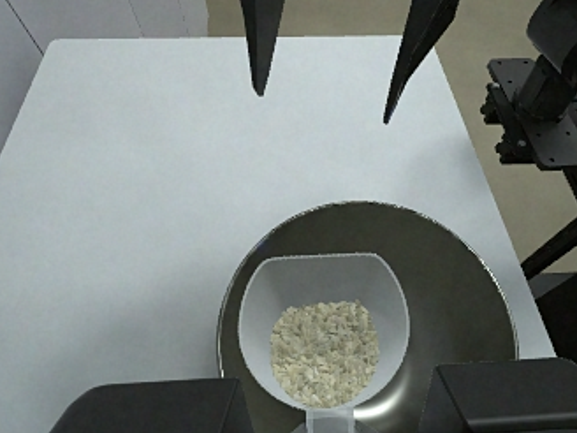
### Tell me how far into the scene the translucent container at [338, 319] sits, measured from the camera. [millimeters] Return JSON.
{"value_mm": 199}

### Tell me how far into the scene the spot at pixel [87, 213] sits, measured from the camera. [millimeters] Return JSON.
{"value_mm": 445}

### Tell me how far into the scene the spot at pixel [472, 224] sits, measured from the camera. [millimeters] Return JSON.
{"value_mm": 408}

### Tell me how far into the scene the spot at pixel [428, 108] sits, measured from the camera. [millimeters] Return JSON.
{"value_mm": 512}

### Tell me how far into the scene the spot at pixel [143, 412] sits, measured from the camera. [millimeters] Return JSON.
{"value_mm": 44}

